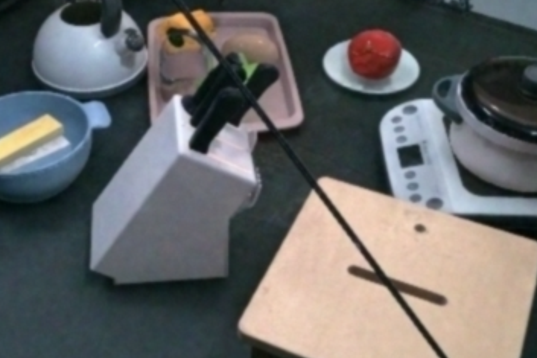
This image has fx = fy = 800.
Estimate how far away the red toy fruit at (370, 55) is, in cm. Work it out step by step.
Real span ≈ 5.3 cm
Edges: (348, 55), (401, 55)
Span in the image = 401 - 348 = 53 px
Distance = focal length · real span / span in the image = 800 · 5.3 / 53 = 80.0 cm
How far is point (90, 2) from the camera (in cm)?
86.2
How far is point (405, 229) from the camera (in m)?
0.518
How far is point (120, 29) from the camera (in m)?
0.819
